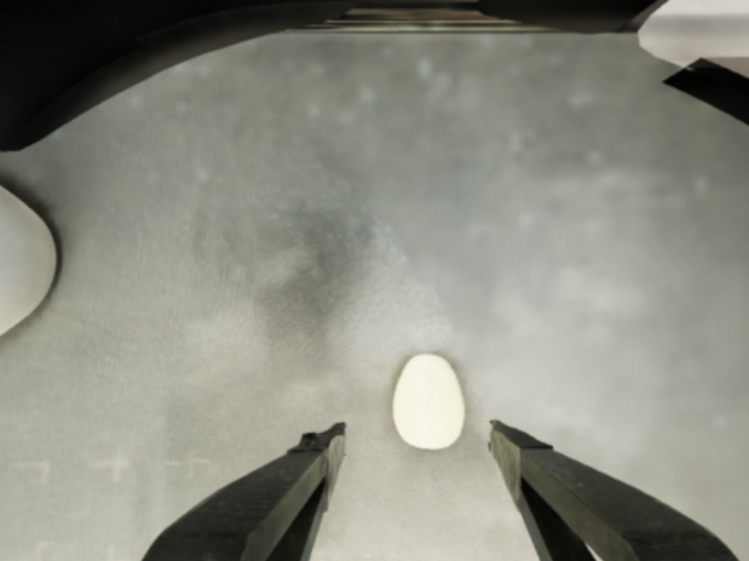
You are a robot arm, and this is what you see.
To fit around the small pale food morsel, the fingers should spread 3.5 centimeters.
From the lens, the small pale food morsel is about 15.3 centimeters away.
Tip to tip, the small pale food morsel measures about 5.0 centimeters.
